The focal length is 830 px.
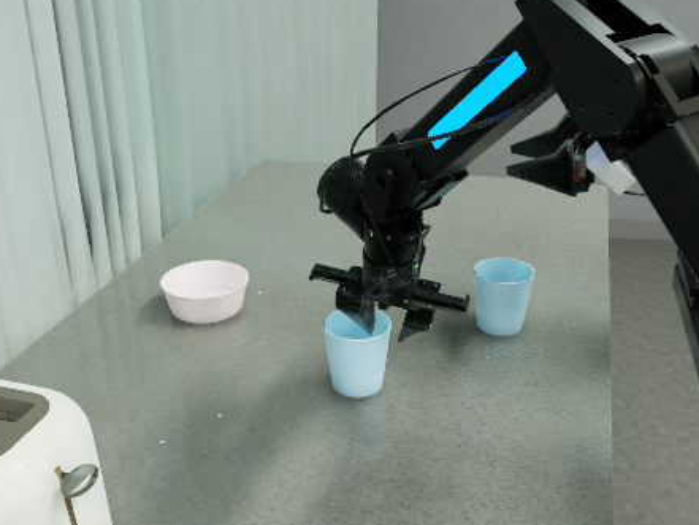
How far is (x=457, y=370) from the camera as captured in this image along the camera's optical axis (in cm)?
102.8

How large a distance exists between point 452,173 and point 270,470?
0.358 metres

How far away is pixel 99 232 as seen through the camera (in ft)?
4.149

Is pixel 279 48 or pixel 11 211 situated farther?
pixel 279 48

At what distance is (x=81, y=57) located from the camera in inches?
46.07

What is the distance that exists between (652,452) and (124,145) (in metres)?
1.578

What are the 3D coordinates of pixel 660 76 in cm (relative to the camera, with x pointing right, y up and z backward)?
(19.9, 11.9, -53.4)

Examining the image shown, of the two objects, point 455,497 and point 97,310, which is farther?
point 97,310

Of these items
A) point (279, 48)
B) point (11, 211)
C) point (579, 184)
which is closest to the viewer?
point (579, 184)

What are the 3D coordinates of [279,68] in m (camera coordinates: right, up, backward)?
(-0.167, 0.463, -1.978)

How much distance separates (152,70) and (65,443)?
3.130 ft

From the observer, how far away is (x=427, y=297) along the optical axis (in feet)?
2.883

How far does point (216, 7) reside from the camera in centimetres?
159.5

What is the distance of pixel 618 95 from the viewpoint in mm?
537

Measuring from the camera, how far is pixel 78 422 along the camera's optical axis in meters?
0.660

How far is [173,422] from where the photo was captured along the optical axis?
92.9 centimetres

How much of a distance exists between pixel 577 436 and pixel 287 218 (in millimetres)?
747
